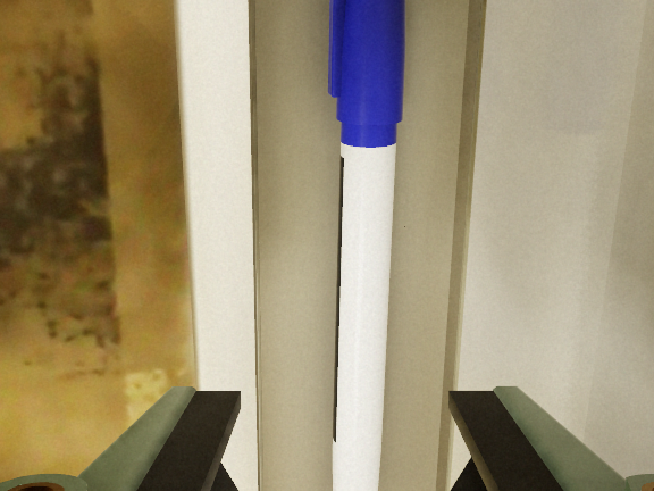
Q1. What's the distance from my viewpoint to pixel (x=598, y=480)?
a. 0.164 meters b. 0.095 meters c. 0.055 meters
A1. b.

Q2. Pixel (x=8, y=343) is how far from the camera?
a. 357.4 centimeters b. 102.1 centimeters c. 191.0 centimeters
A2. b.

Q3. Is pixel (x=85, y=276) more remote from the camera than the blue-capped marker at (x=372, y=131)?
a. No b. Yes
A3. b.

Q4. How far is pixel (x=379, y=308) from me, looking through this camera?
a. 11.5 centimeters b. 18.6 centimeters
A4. b.

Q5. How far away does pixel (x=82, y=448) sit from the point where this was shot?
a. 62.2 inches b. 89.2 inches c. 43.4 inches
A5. c.

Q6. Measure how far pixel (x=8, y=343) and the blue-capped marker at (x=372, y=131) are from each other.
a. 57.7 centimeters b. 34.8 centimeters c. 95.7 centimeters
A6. c.

